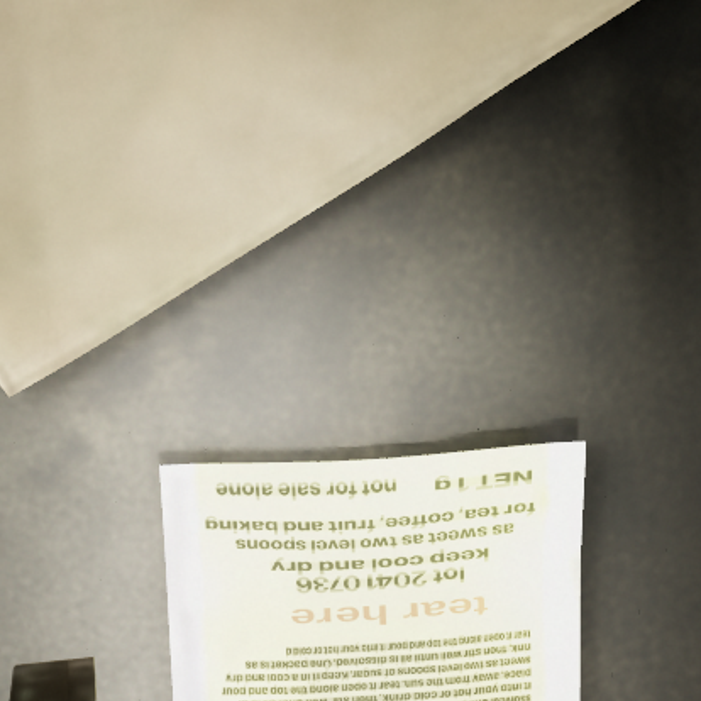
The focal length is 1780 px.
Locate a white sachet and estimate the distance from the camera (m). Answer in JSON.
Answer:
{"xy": [366, 627], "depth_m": 0.239}

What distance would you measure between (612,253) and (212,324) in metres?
0.052

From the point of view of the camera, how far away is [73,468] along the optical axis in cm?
23.3

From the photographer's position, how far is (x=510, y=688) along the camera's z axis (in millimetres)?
245

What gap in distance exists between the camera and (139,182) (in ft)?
0.723

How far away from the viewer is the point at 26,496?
9.18 inches

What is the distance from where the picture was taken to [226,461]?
0.772 ft

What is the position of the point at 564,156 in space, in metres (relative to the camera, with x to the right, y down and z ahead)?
(0.027, -0.024, 0.231)

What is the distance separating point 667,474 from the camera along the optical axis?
24.4 cm

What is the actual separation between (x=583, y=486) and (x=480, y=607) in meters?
0.021

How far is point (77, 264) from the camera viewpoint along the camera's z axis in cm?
22.2

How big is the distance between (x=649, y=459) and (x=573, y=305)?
0.024 meters

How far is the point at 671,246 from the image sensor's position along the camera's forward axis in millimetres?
236

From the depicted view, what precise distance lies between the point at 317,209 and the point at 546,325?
0.112 feet

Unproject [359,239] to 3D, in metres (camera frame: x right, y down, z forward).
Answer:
(0.001, -0.014, 0.230)
